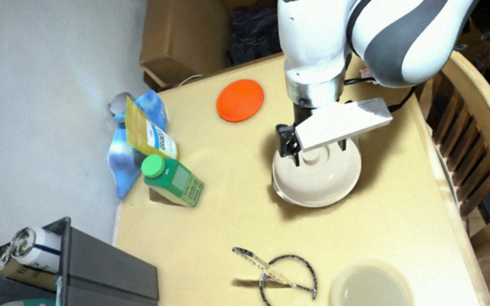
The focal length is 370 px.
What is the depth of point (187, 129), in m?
1.171
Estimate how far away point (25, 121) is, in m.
0.891
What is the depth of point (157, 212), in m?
1.061
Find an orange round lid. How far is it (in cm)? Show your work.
Location: (233, 109)
Edge pixels: (222, 118), (257, 83)
Span in the image = sqrt((257 - 222)^2 + (118 - 83)^2) = 49 px
Actual span ≈ 15.6 cm
Depth = focal length * actual span / span in the image = 370 * 15.6 / 49 = 117.8 cm
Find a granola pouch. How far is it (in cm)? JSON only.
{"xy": [147, 144], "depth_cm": 99.6}
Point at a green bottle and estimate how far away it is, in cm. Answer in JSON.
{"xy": [170, 187], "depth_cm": 90.7}
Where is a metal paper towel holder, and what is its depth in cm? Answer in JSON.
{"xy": [245, 252], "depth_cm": 58.5}
